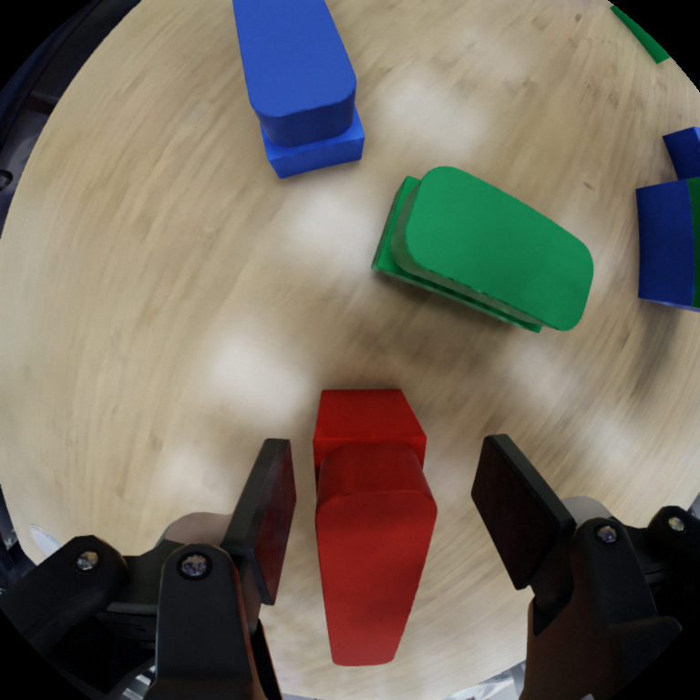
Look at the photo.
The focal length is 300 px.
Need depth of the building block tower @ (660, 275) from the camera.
90 millimeters.
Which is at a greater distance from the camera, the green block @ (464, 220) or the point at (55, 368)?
The point at (55, 368).
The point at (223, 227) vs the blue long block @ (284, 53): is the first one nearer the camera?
No.
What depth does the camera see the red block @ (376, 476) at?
63 millimeters.
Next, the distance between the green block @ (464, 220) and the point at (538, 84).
120 millimeters.
